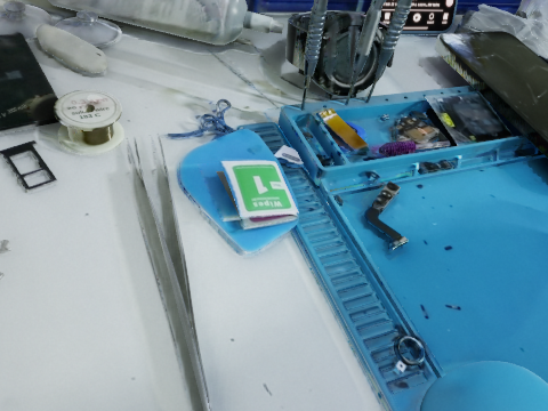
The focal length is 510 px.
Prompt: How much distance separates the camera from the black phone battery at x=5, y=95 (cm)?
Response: 28.1

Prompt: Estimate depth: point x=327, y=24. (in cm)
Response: 31.0

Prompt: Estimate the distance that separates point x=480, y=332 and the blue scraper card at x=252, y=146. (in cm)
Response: 14.9

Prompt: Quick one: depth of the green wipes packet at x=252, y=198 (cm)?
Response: 24.4

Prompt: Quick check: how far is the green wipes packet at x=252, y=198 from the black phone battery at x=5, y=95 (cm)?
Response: 15.4

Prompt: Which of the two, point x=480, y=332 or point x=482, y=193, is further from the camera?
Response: point x=482, y=193

